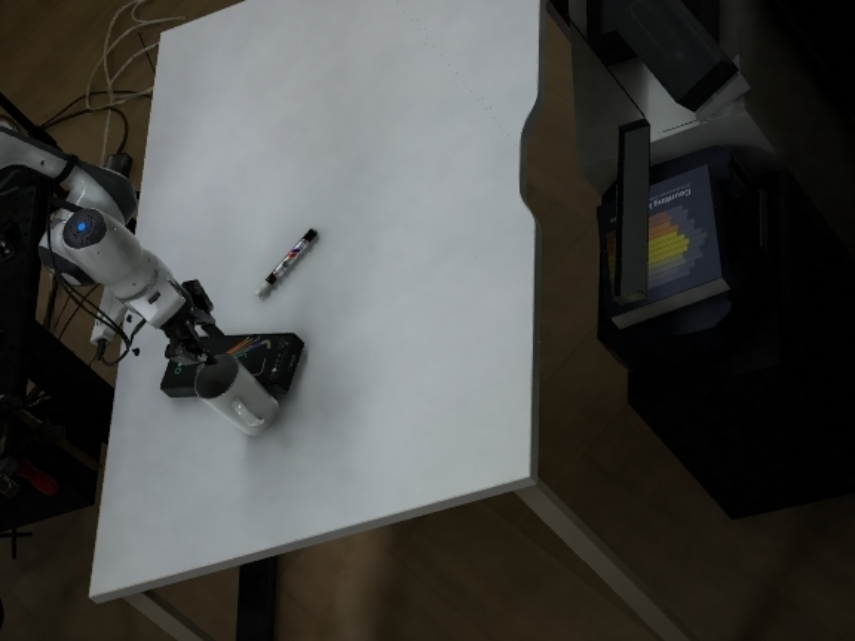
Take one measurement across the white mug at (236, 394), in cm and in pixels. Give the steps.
Actual size ≈ 7.8 cm
Opposite edges: (219, 412), (255, 377)
Size in pixels = √((255 - 219)² + (412 - 377)²) = 50 px
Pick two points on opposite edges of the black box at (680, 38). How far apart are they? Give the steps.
Actual size ≈ 11.9 cm
Opposite edges: (647, 67), (700, 22)
Size in pixels = √((700 - 647)² + (67 - 22)²) = 70 px
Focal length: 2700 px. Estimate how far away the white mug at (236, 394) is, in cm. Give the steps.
Distance = focal length × actual size / size in pixels = 2700 × 7.8 / 50 = 421.2 cm
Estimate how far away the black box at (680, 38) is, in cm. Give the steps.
Distance = focal length × actual size / size in pixels = 2700 × 11.9 / 70 = 459.0 cm
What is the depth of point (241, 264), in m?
4.52
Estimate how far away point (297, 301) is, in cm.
439.6
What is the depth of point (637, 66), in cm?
455.6
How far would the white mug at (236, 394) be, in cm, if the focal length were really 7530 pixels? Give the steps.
Distance = focal length × actual size / size in pixels = 7530 × 7.8 / 50 = 1174.7 cm
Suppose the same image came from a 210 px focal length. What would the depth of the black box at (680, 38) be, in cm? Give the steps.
Distance = focal length × actual size / size in pixels = 210 × 11.9 / 70 = 35.7 cm
